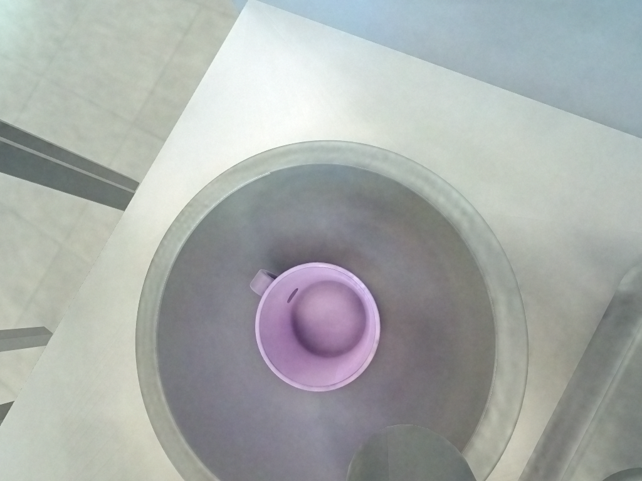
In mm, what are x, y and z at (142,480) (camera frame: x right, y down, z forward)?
(-75, 102, 152)

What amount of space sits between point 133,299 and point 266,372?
0.078 metres

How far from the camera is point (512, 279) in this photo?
13.3 cm

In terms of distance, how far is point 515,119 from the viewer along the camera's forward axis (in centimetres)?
14.3

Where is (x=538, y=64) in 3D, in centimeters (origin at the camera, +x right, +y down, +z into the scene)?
(7.6, -6.1, 12.5)

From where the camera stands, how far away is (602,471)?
0.353 feet

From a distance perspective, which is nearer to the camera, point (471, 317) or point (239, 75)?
point (471, 317)

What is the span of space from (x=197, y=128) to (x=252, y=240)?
0.203 ft

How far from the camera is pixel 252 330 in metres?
0.202

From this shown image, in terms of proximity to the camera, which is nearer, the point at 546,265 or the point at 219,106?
the point at 546,265

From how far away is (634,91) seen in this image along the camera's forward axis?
116mm

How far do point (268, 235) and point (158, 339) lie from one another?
73 mm

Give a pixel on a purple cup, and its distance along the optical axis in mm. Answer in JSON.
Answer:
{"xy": [328, 309], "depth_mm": 199}

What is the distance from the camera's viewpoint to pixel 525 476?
0.123m

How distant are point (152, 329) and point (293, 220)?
3.36 inches

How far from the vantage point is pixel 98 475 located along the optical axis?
0.157 m

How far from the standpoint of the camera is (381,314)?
0.196m
